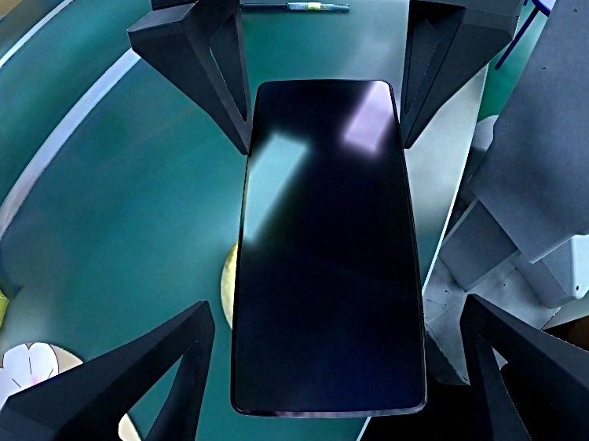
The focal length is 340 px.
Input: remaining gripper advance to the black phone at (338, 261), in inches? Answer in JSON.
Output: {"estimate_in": 0.8}
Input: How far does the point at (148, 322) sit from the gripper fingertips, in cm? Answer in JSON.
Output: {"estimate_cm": 17.0}
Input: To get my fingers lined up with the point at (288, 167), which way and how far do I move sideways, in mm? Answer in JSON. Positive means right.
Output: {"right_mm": -21}
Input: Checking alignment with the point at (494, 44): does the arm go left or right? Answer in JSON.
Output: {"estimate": "right"}
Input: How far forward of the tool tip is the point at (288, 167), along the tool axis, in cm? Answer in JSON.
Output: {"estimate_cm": 5.3}
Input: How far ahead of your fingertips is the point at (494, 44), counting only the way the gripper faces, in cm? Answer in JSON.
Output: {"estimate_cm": 1.5}
